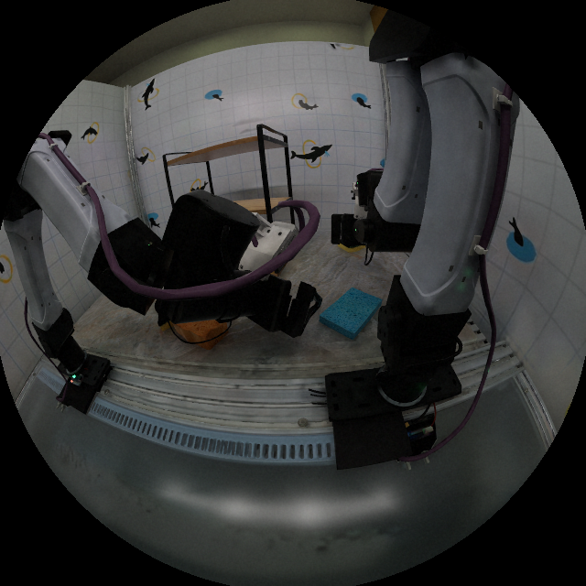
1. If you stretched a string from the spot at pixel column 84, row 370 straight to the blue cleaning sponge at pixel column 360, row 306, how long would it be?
59.1 centimeters
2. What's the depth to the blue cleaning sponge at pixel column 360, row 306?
38.5 centimeters
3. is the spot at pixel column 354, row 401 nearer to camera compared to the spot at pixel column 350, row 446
no
